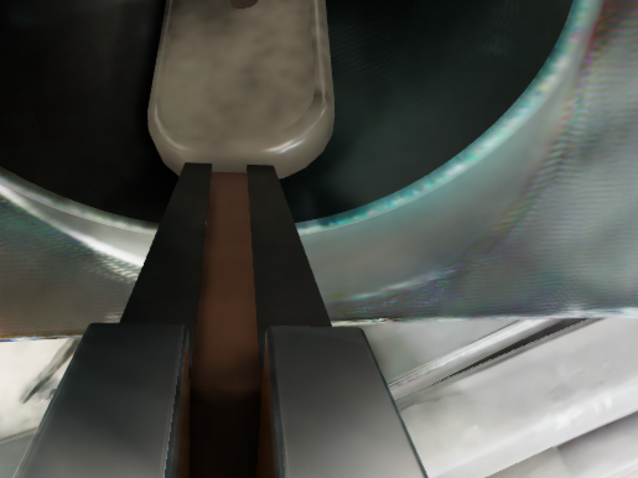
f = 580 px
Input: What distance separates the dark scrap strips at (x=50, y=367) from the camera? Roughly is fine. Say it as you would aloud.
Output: Eighty-seven centimetres
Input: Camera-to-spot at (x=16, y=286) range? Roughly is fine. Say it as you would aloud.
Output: Ten centimetres
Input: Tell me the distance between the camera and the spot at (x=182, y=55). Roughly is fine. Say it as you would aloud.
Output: Nine centimetres
